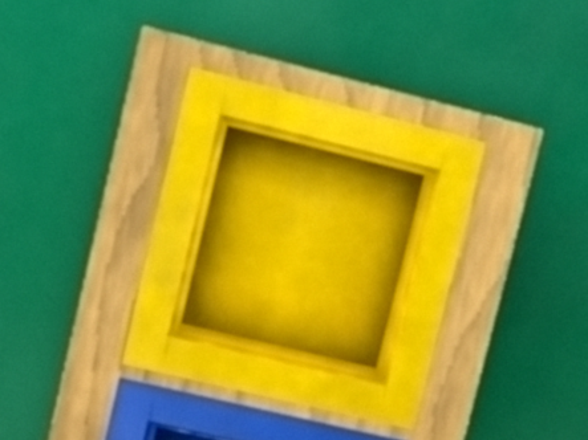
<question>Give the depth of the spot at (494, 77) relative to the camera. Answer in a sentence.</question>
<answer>The camera is separated from the spot at (494, 77) by 187 mm.</answer>
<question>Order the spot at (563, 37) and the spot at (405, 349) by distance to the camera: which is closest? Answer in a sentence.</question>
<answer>Between the spot at (563, 37) and the spot at (405, 349), the one that comes first in depth is the spot at (405, 349).</answer>
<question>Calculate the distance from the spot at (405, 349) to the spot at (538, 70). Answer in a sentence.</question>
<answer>Between the spot at (405, 349) and the spot at (538, 70), the distance is 75 mm.</answer>
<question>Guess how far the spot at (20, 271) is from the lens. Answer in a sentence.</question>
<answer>The distance between the camera and the spot at (20, 271) comes out to 186 mm.</answer>
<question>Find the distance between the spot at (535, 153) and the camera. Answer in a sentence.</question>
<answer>From the lens, the spot at (535, 153) is about 139 mm away.</answer>
